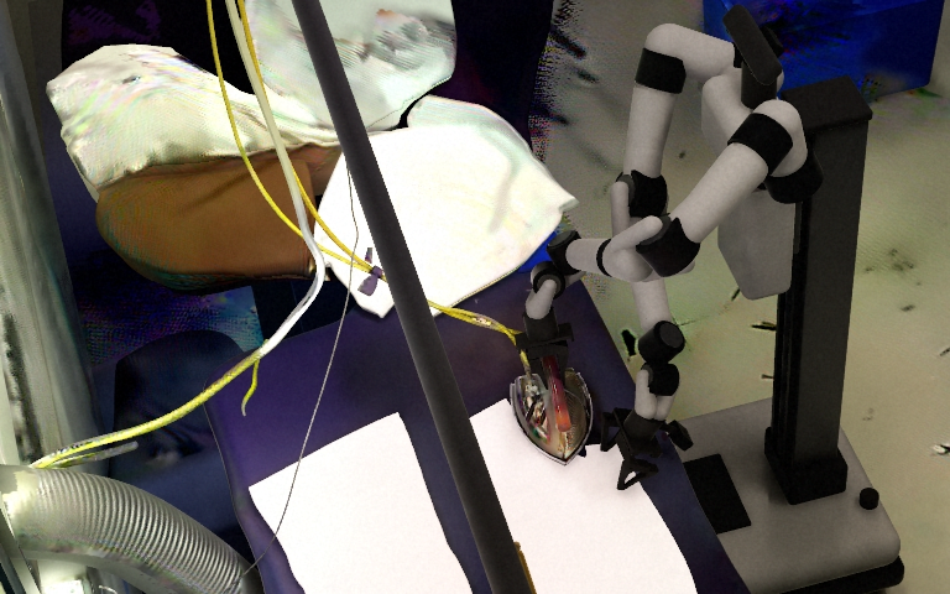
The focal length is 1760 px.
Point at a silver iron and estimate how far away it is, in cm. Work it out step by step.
Position in the image: (539, 422)
Edge pixels: (514, 381), (589, 433)
Apparent size = √((589 − 514)² + (433 − 381)²) = 91 px
Actual size ≈ 17.4 cm
Distance = focal length × actual size / apparent size = 1760 × 17.4 / 91 = 336.5 cm
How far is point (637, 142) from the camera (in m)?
3.091
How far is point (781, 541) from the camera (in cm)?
363.7
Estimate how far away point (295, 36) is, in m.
3.810
